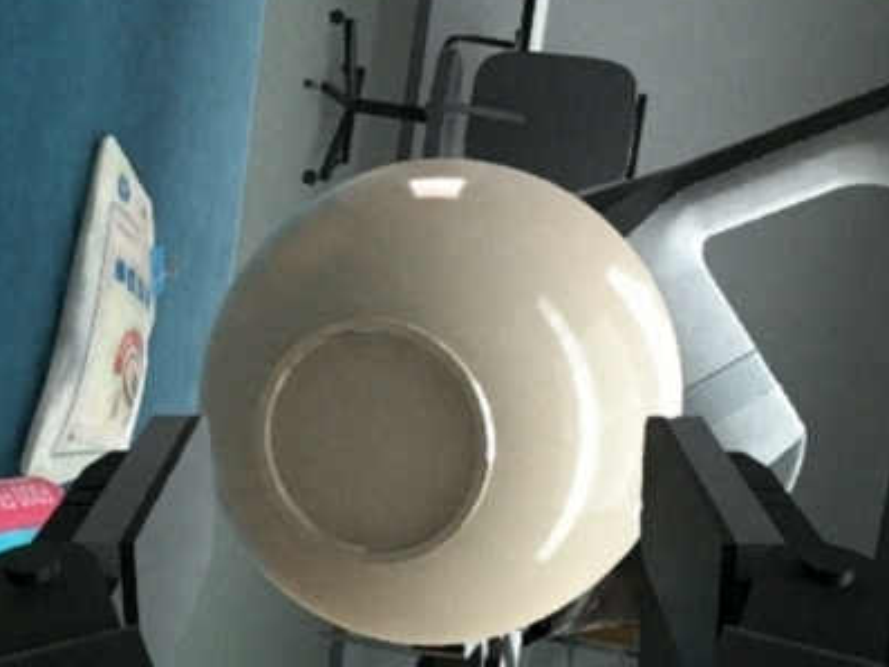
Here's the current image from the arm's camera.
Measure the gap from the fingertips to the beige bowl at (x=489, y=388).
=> 2.7 inches
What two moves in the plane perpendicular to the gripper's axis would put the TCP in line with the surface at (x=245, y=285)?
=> Left by 1.6 inches; up by 0.0 inches
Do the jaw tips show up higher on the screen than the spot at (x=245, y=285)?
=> No
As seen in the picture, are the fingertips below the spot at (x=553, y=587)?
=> No
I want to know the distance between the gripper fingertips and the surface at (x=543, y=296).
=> 3.2 inches
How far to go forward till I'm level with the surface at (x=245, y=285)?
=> 3.8 inches
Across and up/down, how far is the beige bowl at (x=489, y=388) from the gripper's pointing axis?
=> Right by 0.5 inches; down by 0.4 inches
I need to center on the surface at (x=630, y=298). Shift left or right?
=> Right
